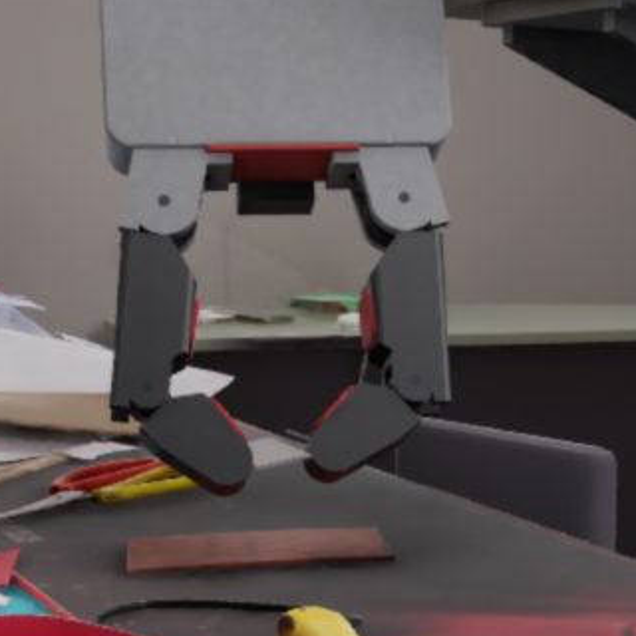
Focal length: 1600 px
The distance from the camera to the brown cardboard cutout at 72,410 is 126 cm.
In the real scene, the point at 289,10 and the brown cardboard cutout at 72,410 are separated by 51 cm, point to point.
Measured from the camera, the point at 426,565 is 83 cm away.
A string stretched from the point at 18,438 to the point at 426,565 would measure 48 cm.
